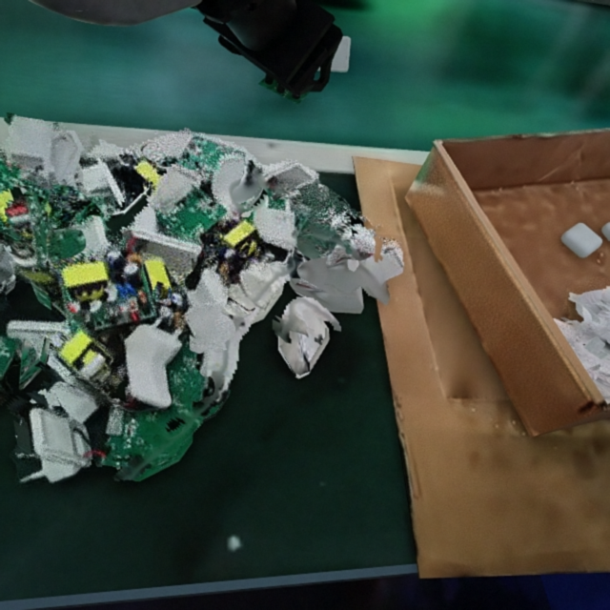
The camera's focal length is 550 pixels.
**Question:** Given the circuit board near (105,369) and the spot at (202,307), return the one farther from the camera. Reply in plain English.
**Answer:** Probably the spot at (202,307).

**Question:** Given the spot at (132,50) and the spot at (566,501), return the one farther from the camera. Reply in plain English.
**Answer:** Probably the spot at (132,50).

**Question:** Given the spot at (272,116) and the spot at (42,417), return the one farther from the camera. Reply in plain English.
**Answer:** Probably the spot at (272,116).

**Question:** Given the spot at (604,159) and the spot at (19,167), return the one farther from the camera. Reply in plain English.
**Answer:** Probably the spot at (604,159).

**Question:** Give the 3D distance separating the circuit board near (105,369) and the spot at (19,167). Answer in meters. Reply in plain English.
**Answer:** Looks like 0.18 meters.

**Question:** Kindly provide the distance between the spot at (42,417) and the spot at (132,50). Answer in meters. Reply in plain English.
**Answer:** Somewhere around 0.43 meters.

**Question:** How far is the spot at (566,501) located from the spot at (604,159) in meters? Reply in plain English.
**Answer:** I get 0.37 meters.

